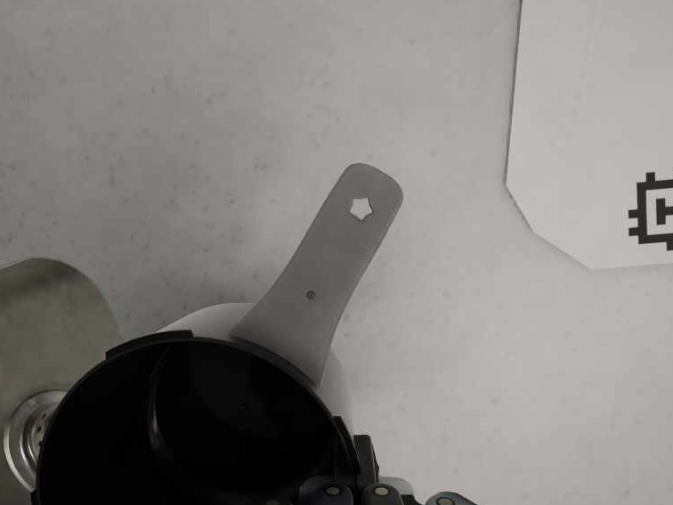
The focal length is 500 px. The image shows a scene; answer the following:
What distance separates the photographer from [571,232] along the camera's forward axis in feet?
0.891

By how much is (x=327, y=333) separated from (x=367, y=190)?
1.99 inches

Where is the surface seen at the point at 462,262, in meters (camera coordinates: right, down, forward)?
(0.070, 0.005, 0.281)

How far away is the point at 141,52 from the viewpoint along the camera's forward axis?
0.929 ft

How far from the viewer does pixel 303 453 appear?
0.250m

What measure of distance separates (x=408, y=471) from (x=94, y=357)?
318 mm

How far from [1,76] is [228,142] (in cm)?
13.9

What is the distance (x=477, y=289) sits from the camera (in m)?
0.282

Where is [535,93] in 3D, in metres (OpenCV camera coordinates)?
(0.105, -0.083, 0.265)

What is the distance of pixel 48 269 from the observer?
445 millimetres

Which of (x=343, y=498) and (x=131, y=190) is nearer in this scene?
(x=343, y=498)

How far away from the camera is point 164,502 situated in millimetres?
237

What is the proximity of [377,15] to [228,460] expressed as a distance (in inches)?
9.59

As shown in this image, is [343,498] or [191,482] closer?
[343,498]

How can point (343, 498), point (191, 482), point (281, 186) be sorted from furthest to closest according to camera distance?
point (281, 186) > point (191, 482) > point (343, 498)

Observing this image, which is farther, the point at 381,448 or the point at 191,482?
the point at 381,448

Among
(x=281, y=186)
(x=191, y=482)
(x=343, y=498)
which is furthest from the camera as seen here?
(x=281, y=186)

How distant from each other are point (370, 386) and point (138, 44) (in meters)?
0.235

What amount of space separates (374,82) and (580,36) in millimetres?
108

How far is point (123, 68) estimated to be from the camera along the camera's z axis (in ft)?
0.936

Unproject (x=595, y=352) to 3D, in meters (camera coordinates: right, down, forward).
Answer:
(0.144, 0.055, 0.280)

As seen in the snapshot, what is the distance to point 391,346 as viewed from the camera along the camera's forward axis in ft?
0.951

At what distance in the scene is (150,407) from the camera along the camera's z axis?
0.250 m
